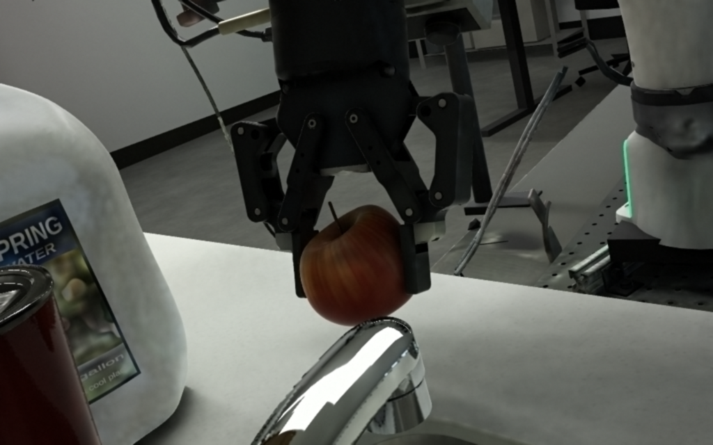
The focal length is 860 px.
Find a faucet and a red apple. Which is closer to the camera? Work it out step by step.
Faucet: at (343, 388), depth ~ 21.7 cm
Red apple: at (356, 245), depth ~ 44.7 cm
Comparison: 21.7 < 44.7
Answer: faucet
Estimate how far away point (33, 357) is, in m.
0.348
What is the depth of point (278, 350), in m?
0.586
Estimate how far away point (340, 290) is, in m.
0.446
